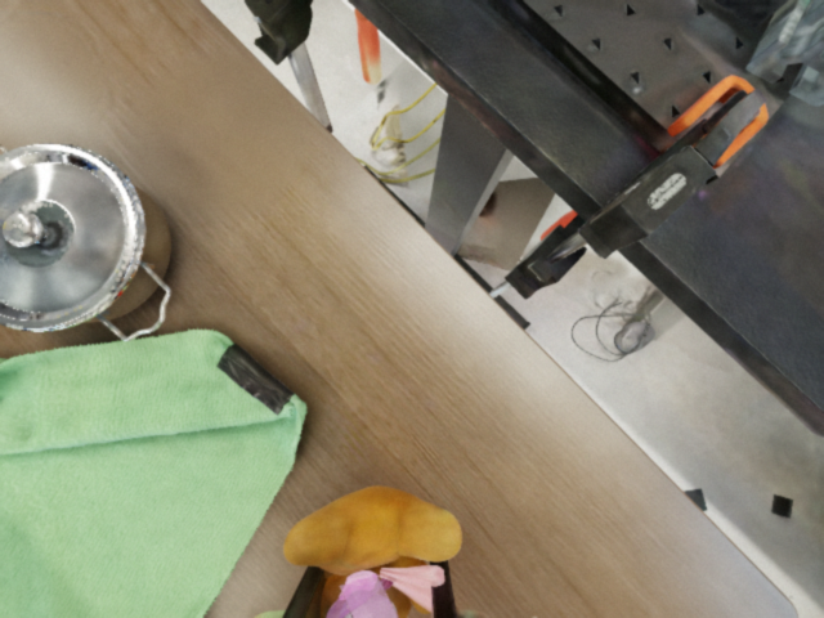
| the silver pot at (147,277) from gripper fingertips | 193 mm |
